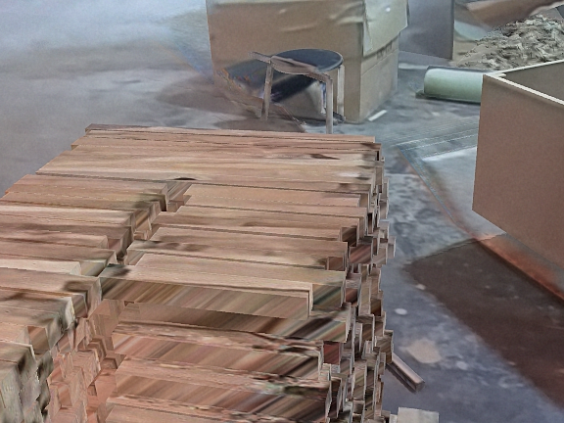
farther from lens, the point at (313,288) or the point at (410,416) = the point at (410,416)
the point at (541,107)–the point at (131,205) distance = 1229 mm
distance between the point at (291,259) and the wooden plank @ (167,282) = 130 mm
less depth (the point at (528,108) vs the point at (291,259)) = the point at (291,259)
the wooden plank @ (167,282) camera distance = 713 mm
the point at (541,107) farther than the point at (170,305) by = 1024 mm
the point at (170,305) to the point at (313,288) dist = 148 mm
